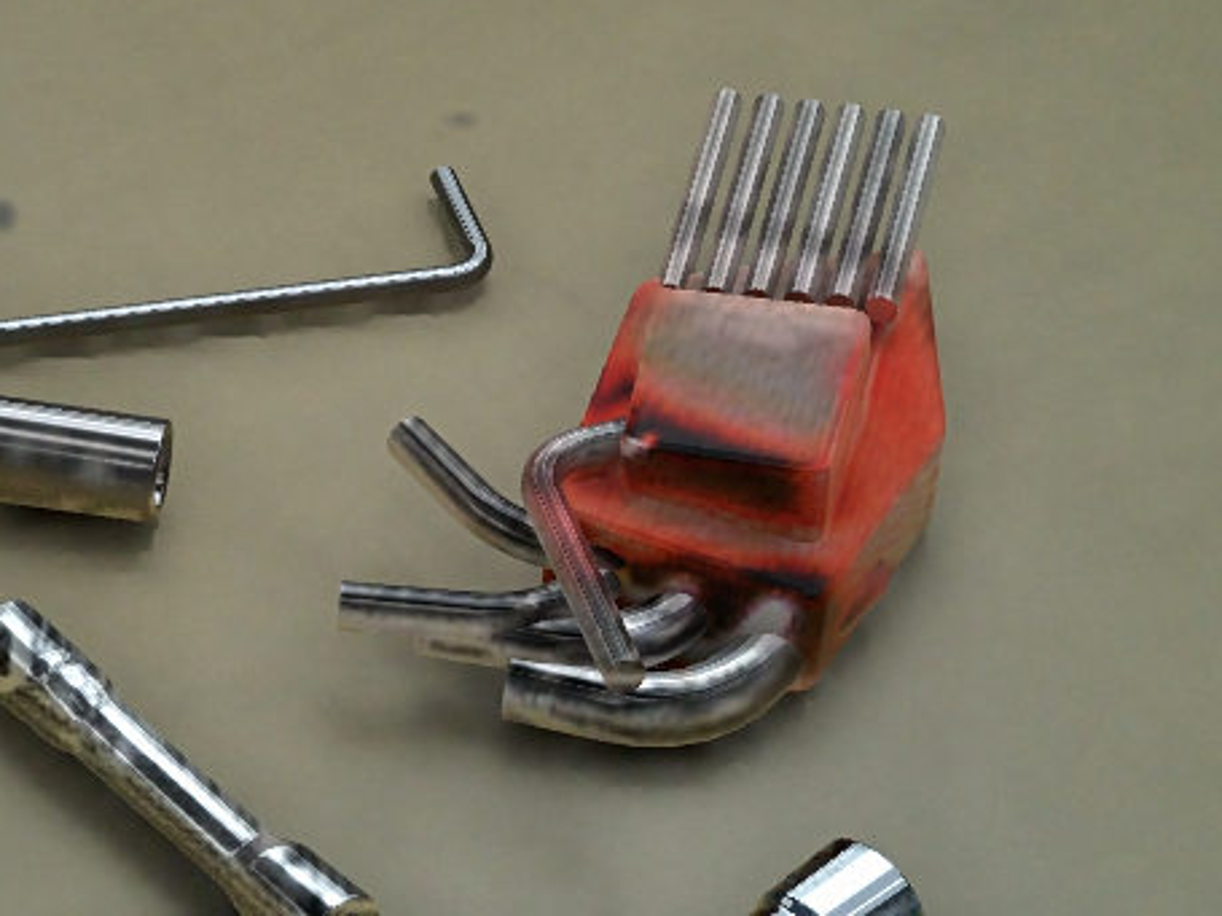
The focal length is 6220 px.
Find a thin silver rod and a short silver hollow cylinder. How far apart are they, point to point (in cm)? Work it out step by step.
Thin silver rod: at (41, 331), depth ≈ 83.6 cm
Short silver hollow cylinder: at (116, 449), depth ≈ 80.2 cm
Gap in the image plane ≈ 1.9 cm
Depth gap = 83.6 - 80.2 = 3.4 cm
Straight-line distance = sqrt(gap in the image plane^2 + depth gap^2) = sqrt(1.9^2 + 3.4^2) = 3.9 cm
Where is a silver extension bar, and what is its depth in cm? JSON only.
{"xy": [277, 871], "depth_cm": 74.0}
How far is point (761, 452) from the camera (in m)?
0.78
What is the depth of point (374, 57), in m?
0.90
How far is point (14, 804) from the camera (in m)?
0.76
